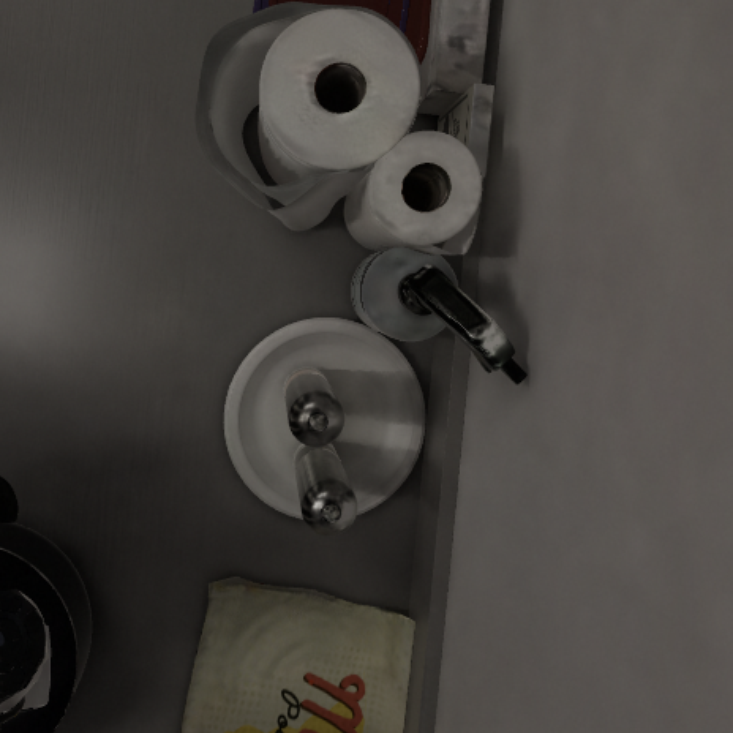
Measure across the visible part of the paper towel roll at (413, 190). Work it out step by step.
Real size ≈ 9.5 cm
Edge pixels: (409, 247), (419, 131)
Apparent size = sqrt((419 - 409)^2 + (247 - 131)^2) = 116 px
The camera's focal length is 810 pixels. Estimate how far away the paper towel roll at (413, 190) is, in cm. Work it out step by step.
Distance = focal length * real size / apparent size = 810 * 9.5 / 116 = 66.3 cm
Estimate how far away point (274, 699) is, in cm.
91.7
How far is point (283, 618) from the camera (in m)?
0.918
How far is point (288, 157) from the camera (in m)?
0.674
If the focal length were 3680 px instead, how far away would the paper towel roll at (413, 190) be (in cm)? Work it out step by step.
Distance = focal length * real size / apparent size = 3680 * 9.5 / 116 = 301.4 cm
